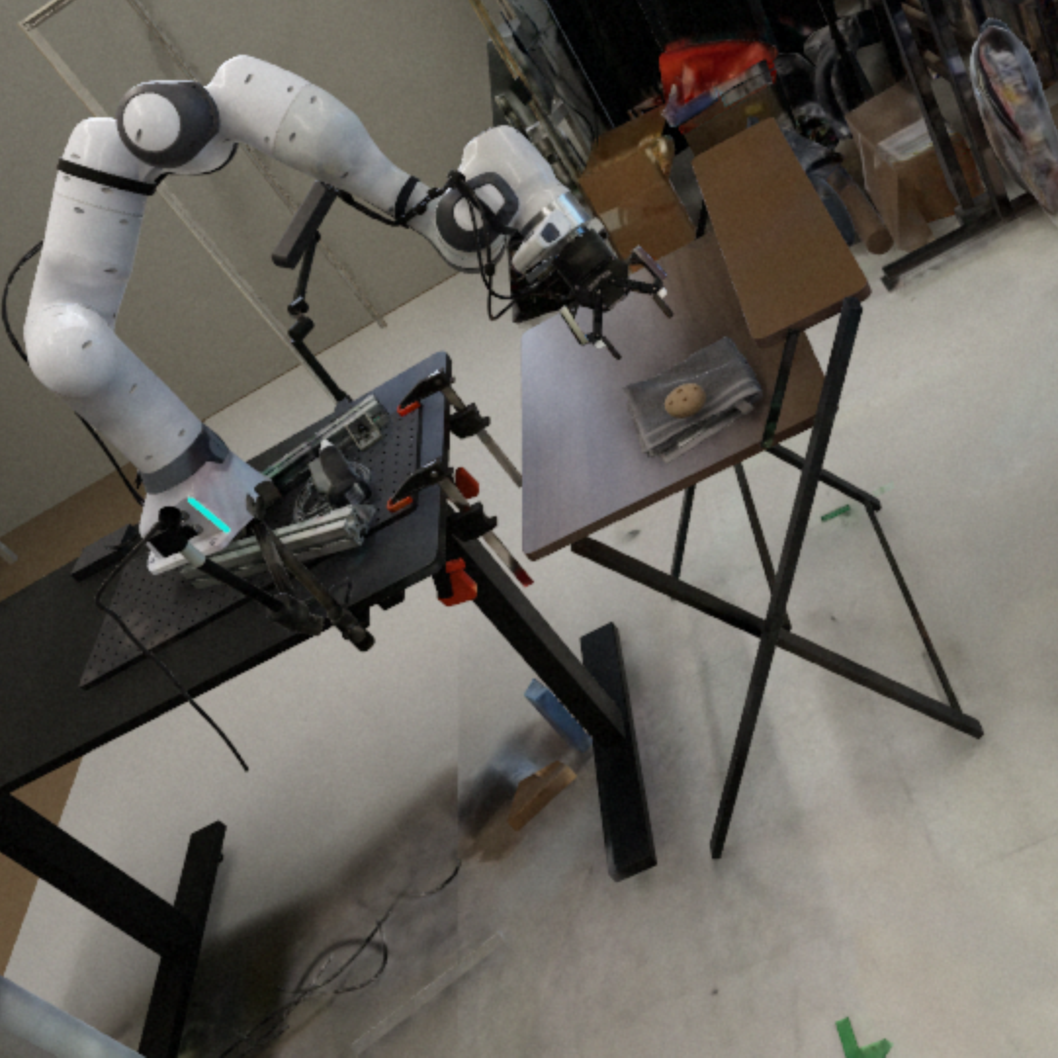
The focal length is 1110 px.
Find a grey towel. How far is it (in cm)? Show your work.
Location: (736, 380)
Opposite edges: (635, 430), (753, 371)
Span in the image = √((753 - 635)² + (430 - 371)²) = 132 px
True span ≈ 18.4 cm
Distance = focal length · true span / span in the image = 1110 · 18.4 / 132 = 154.7 cm
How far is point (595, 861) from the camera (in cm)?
197.0
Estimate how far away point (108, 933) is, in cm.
250.4
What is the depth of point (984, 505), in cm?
211.8
